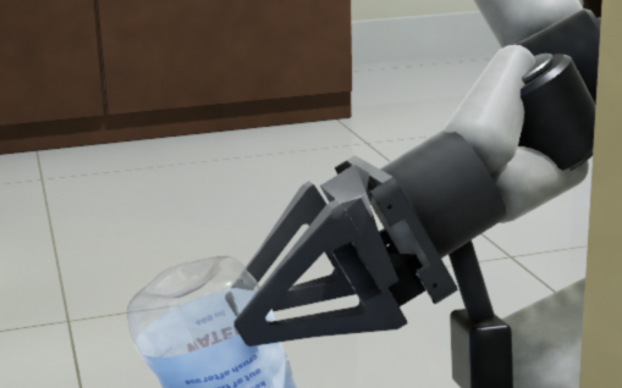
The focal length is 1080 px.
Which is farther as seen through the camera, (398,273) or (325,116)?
(325,116)

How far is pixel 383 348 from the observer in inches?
48.98

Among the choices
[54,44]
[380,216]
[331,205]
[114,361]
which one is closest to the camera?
[331,205]

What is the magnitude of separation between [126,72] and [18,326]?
81.7 cm

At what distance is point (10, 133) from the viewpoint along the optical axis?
2029 mm

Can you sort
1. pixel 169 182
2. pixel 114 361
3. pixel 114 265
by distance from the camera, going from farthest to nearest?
pixel 169 182 > pixel 114 265 > pixel 114 361

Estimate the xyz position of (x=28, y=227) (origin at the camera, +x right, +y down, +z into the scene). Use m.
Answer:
(-0.435, 0.052, 1.658)

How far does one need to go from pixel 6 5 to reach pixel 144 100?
308mm

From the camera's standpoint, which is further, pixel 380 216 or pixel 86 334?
pixel 86 334

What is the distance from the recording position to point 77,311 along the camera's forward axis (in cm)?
136.2

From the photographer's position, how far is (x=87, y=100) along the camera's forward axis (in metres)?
2.036

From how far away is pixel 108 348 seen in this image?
126.3 cm

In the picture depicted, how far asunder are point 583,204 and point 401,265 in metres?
1.210

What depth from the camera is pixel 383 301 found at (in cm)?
51.3

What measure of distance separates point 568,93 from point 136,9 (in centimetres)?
154.5

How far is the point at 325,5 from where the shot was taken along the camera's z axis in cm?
211.3

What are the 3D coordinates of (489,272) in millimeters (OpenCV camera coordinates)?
(239, 105, 1444)

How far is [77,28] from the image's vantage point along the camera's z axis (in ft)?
6.530

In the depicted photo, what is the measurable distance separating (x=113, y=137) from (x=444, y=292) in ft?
5.392

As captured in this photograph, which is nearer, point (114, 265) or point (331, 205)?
point (331, 205)

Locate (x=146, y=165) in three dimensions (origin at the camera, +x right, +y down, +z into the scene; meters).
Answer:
(-0.299, -0.052, 1.949)

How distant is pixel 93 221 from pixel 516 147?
1.209 m

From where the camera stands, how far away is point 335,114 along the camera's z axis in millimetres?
2206
